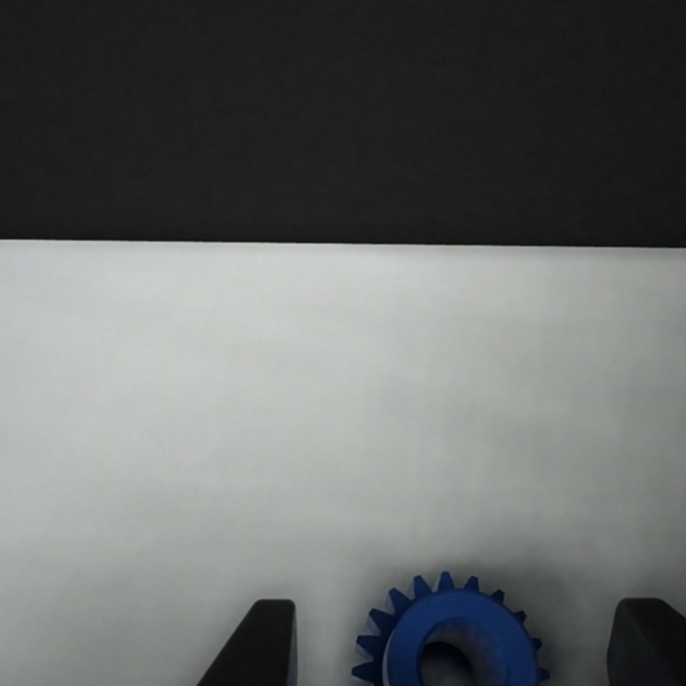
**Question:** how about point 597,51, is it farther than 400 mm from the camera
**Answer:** No.

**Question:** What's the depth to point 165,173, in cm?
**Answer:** Roughly 13.9 cm from the viewpoint.

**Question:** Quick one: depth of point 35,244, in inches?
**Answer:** It's 4.9 in away.

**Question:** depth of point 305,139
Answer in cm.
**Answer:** About 14.3 cm.

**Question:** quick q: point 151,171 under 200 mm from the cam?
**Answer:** Yes.

